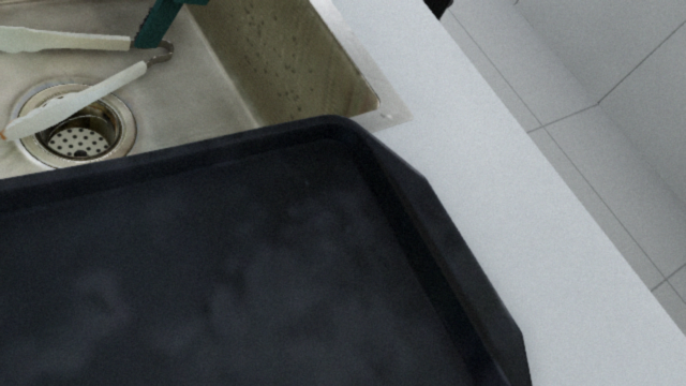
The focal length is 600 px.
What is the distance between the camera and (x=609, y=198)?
1902 millimetres

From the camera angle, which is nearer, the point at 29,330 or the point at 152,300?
the point at 29,330

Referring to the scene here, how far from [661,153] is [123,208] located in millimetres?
2062

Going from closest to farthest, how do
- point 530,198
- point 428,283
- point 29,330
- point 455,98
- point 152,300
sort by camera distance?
point 29,330, point 152,300, point 428,283, point 530,198, point 455,98

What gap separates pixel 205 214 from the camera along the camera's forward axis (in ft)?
1.293

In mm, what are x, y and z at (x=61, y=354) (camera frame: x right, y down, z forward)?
(-152, 87, 323)

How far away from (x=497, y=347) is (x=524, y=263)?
0.331 ft

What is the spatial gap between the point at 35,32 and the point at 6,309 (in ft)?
1.272

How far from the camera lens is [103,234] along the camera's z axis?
14.31 inches

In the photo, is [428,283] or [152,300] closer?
[152,300]

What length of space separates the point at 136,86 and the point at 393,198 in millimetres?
363

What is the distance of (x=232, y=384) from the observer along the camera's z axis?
0.347 metres

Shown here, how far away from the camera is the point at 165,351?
0.343 meters

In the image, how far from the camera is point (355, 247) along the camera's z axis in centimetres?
42.3

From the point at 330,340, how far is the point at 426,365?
68mm

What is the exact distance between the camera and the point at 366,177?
1.497ft

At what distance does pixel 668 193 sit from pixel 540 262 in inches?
71.12

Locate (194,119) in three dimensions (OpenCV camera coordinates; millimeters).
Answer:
(-164, -81, 660)

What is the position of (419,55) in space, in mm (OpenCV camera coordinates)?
(73, -132, 572)

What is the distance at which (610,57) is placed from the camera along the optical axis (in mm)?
2070

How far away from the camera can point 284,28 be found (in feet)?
1.973

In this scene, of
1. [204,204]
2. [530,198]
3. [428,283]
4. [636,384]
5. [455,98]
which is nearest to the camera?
[204,204]

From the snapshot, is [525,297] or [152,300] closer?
[152,300]
